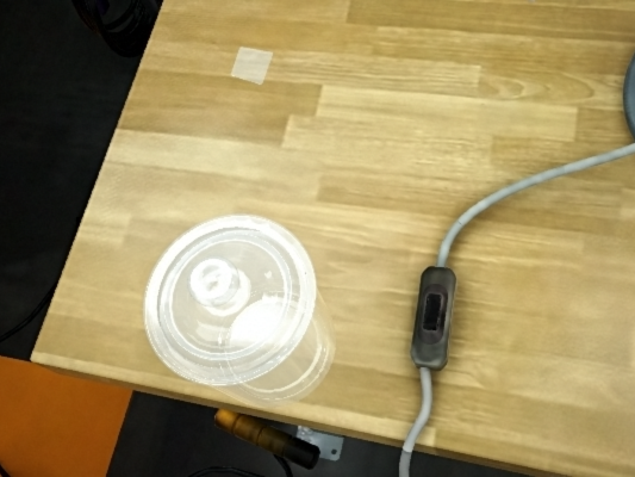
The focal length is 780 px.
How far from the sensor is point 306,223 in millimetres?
526

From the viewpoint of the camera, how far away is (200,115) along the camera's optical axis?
0.58 meters

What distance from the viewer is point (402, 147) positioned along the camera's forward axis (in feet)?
1.75

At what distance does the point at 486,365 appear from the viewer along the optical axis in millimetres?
464

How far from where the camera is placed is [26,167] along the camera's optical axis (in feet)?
5.03

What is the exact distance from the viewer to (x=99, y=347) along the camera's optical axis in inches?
20.56

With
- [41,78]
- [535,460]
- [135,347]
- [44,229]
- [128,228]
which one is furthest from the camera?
[41,78]

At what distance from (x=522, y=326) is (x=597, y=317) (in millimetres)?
44

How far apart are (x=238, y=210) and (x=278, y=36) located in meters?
0.14

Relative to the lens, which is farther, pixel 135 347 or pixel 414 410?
pixel 135 347

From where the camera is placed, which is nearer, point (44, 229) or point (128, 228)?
point (128, 228)

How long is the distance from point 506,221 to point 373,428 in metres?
0.15

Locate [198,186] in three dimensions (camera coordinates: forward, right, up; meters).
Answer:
(0.555, -0.084, 0.037)

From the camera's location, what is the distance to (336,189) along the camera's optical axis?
531 mm

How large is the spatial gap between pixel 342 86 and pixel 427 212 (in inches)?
4.67

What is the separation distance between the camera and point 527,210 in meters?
0.50

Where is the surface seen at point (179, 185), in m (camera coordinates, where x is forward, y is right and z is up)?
(0.558, -0.098, 0.038)
